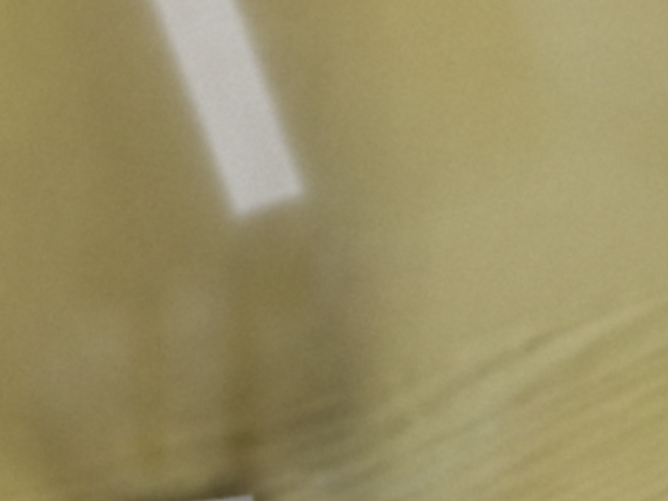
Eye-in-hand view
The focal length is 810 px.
Give me the range from the camera to pixel column 346, row 481. No need to be exact.
0.18 m.

From the viewpoint of this shot, is pixel column 662, row 312 under 0.11 m away? Reply YES or NO.
NO.

Find the depth of pixel column 440, row 493. No need to be exact.
0.18 m.

depth check: pixel column 292, row 235 beyond pixel column 608, row 366? Reply YES or NO.
NO.

